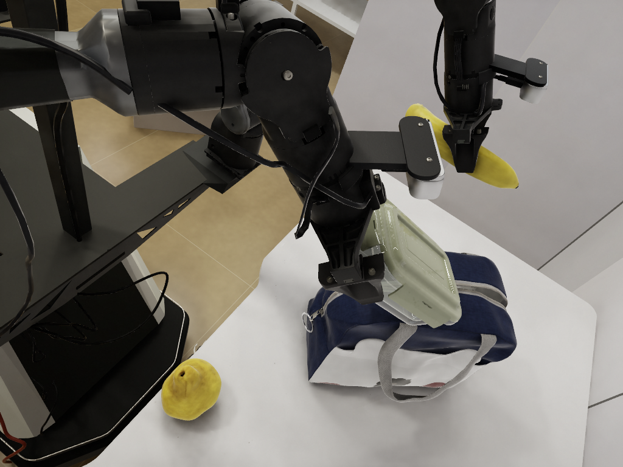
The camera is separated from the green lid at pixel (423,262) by 0.41m.
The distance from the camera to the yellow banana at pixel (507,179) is 0.58m.
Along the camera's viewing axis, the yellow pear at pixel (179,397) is 0.49m out.
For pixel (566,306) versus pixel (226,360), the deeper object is pixel (566,306).
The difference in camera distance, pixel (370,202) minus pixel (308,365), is -0.26m.
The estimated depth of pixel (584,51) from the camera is 1.15m.
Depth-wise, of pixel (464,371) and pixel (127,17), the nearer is pixel (127,17).
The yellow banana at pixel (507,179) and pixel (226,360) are 0.47m apart.
